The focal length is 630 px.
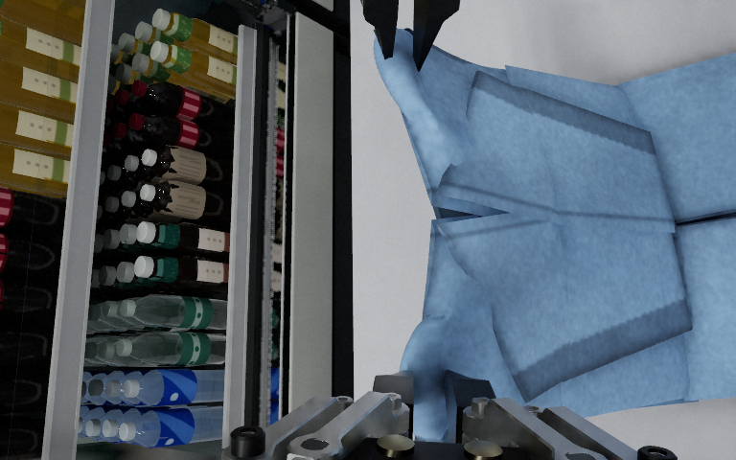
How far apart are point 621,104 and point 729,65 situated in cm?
5.7

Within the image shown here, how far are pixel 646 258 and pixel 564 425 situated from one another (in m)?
0.18

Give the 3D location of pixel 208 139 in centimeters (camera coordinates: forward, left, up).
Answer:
(130.5, 33.3, 18.9)

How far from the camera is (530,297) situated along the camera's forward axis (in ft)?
0.87

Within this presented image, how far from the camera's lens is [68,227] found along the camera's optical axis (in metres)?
1.03

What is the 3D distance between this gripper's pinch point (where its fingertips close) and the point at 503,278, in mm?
55

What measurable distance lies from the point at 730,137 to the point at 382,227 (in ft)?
0.82

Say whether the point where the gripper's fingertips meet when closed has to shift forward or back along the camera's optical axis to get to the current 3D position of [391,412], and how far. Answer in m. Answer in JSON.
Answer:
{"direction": "back", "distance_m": 0.076}

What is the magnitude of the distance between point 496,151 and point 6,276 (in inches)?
40.10

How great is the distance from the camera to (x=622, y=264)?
0.29 m

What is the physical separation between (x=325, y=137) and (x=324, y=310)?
0.38m

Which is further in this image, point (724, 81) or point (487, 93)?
point (724, 81)

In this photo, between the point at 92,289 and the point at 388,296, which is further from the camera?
the point at 92,289

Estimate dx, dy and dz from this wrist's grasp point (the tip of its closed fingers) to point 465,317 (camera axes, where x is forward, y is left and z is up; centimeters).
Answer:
(0.9, -1.5, 2.0)

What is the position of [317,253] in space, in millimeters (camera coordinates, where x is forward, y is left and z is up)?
(1305, 105, -49)

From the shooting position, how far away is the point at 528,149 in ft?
0.94

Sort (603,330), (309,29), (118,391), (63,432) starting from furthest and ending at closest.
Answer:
(309,29), (118,391), (63,432), (603,330)

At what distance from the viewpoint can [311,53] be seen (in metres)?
1.38

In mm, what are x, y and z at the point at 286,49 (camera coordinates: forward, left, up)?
(1339, 175, 386)

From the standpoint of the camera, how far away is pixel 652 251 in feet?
0.99

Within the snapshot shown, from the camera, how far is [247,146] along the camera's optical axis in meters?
1.31

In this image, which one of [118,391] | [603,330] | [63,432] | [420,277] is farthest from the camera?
[118,391]

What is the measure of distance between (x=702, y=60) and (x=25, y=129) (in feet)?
3.30

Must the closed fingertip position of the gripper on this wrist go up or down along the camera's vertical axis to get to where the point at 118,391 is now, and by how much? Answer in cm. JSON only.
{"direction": "down", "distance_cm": 24.4}

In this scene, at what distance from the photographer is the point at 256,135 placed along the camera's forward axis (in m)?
1.33

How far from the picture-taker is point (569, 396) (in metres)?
0.28

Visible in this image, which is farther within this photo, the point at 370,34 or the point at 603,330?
the point at 370,34
